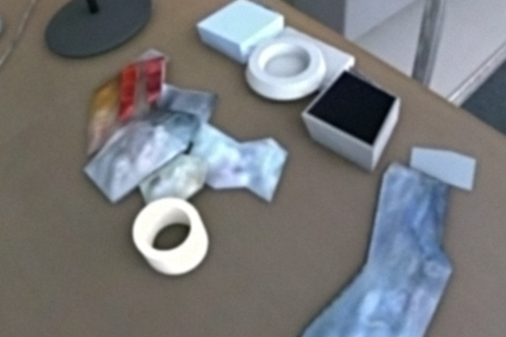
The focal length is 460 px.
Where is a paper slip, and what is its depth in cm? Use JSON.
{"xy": [459, 170], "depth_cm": 53.7}
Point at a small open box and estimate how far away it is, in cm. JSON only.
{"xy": [355, 115], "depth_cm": 54.9}
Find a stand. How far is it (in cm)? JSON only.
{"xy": [125, 10], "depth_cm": 74.4}
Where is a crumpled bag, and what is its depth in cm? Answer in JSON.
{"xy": [251, 174], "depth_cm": 53.0}
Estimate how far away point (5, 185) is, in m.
0.52
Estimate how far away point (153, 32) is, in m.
0.73
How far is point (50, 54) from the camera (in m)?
0.70
